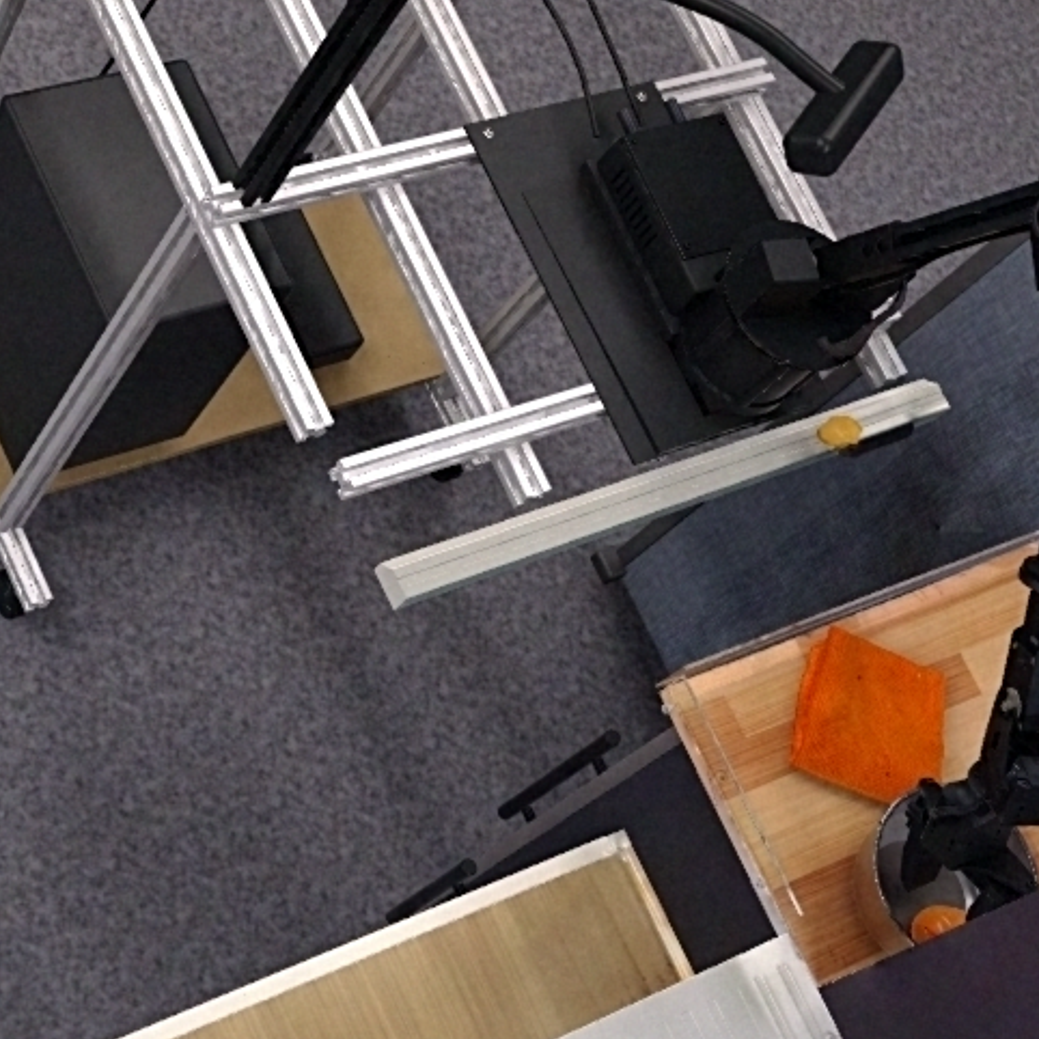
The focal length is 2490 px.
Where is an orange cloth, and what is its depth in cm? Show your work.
Location: (843, 693)
Edges: (799, 692), (943, 746)
Apparent size = sqrt((943 - 799)**2 + (746 - 692)**2) = 154 px
Physical size ~ 10.3 cm
Distance from the camera = focal length * physical size / apparent size = 2490 * 10.3 / 154 = 166.5 cm
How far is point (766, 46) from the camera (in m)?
1.258
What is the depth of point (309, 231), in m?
2.159
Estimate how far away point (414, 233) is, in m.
1.620
